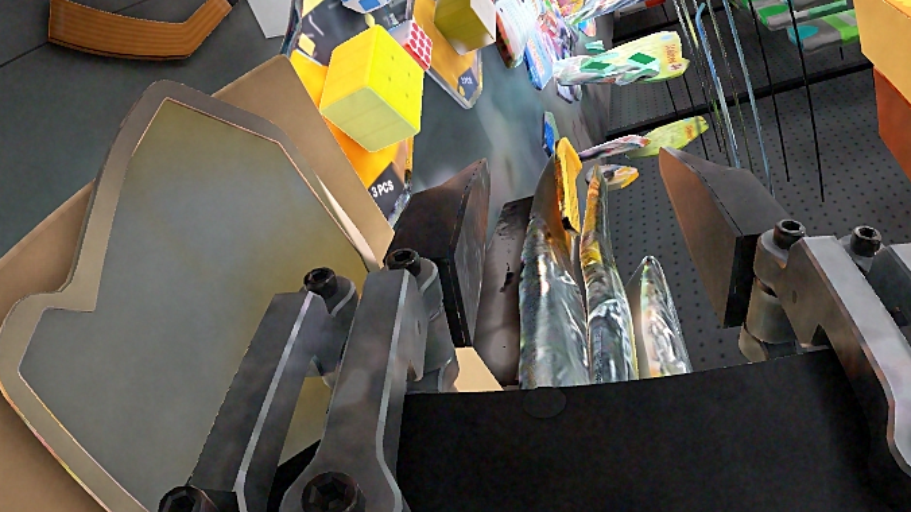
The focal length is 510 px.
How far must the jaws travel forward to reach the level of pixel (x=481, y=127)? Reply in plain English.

Along the tool axis, pixel (x=481, y=127) sits beyond the tool tip by 0.389 metres.

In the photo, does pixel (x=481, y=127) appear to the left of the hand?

Yes

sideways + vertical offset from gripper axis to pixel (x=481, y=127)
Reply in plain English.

To line the gripper up with pixel (x=481, y=127) in its own frame, it should move 0.063 metres to the left and 0.122 metres down.

